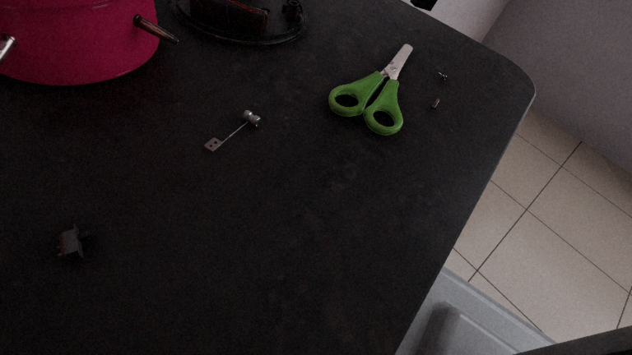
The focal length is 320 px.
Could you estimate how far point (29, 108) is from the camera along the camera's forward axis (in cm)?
17.8

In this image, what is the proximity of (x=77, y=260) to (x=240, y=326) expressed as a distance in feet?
0.246

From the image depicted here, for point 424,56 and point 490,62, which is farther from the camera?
point 490,62

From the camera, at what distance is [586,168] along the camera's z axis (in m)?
1.470

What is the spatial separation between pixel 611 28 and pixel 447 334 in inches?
62.18

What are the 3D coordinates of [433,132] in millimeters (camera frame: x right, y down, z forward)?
(87, -33, 239)

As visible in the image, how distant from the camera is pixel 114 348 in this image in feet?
0.398

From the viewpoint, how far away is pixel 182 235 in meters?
0.153

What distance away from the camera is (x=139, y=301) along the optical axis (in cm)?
13.2

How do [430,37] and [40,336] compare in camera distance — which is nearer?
[40,336]

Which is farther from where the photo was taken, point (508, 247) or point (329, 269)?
point (508, 247)

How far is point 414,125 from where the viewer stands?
0.239 meters

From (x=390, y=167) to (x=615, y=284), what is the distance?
1.377 meters

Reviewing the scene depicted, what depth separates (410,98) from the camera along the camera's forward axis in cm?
25.9

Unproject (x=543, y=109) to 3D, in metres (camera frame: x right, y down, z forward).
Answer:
(1.174, -0.350, 1.662)

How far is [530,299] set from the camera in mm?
1001

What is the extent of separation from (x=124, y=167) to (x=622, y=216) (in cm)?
179.2
